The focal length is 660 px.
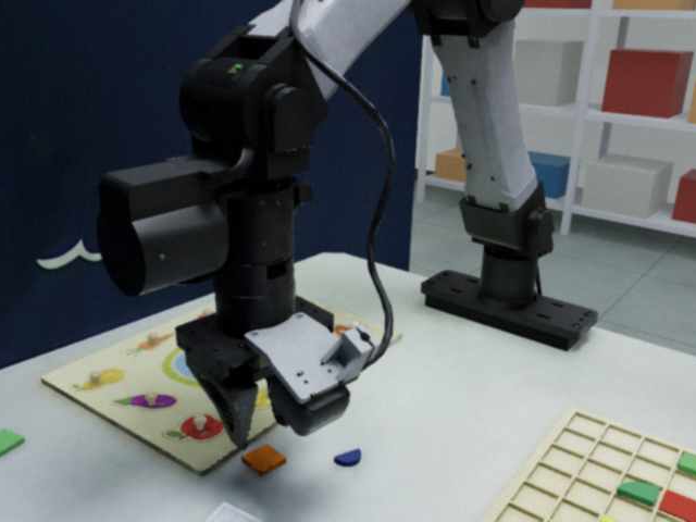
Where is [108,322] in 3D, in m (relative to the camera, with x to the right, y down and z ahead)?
(-0.270, 0.069, 0.741)

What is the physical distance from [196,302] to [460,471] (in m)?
0.413

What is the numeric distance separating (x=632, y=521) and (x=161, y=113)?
1.974 ft

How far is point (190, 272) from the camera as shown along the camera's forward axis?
402mm

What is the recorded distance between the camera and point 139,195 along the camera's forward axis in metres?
0.369

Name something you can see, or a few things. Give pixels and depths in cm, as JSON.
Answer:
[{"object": "purple eggplant puzzle inset", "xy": [137, 401], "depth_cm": 59.3}, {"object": "orange square tile", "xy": [262, 457], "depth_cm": 52.5}, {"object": "green square tile", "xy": [1, 439], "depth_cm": 53.8}, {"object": "red square tile", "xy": [668, 502], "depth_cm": 48.4}]

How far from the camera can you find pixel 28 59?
602 mm

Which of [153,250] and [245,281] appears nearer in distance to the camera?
[153,250]

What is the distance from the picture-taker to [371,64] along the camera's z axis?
3.300 feet

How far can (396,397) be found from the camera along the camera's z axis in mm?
620

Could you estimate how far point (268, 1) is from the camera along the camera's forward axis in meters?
0.819

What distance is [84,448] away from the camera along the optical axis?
21.17 inches

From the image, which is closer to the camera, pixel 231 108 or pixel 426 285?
pixel 231 108

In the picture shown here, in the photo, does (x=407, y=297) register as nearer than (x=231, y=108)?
No

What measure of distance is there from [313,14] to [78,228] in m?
0.383

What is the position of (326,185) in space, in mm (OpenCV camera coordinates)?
(-32, -113, 985)

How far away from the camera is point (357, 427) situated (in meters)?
0.574

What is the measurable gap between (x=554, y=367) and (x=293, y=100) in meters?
0.430
